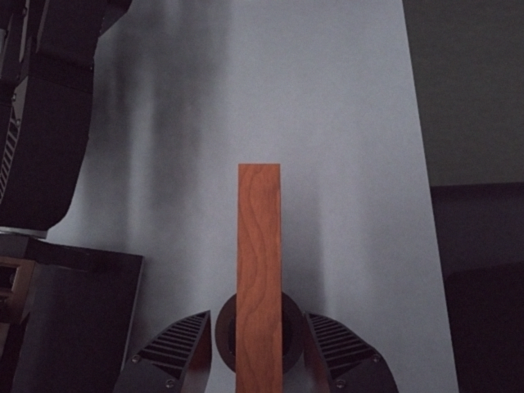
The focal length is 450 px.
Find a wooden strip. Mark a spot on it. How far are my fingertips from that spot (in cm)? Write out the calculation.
Where the fingertips would meet: pixel (257, 334), depth ≈ 20.9 cm
Wooden strip: pixel (253, 241), depth ≈ 20.5 cm
Ahead = object depth - fingertip depth = 20.5 - 20.9 = -0.4 cm
Right of the fingertips ≈ -0.2 cm
Down from the fingertips ≈ -4.4 cm
Total distance = √(ahead² + right² + down²) = √((-0.4)² + (-0.2)² + (-4.4)²) = 4.4 cm
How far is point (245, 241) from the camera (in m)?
0.205
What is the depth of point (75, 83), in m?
0.198
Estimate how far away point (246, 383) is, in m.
0.191
